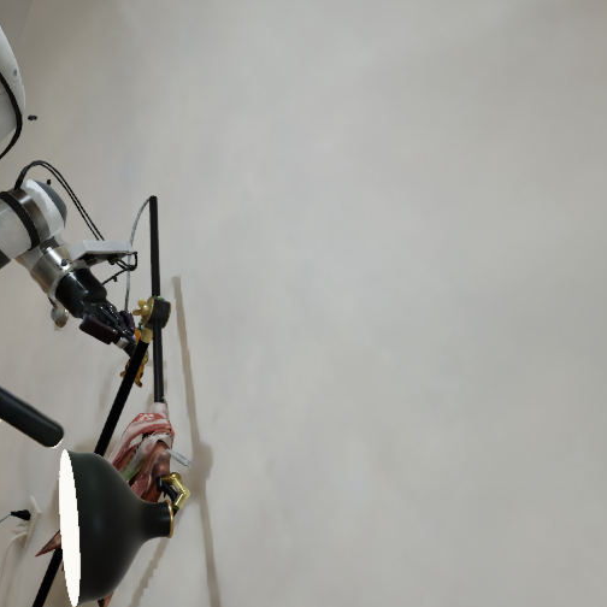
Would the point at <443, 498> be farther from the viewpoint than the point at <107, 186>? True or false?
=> false
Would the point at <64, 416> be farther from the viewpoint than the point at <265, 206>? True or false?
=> true
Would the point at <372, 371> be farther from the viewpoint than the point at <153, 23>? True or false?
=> false
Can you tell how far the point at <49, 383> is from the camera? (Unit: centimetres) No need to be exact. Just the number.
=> 229
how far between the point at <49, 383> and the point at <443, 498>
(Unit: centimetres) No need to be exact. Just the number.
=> 130
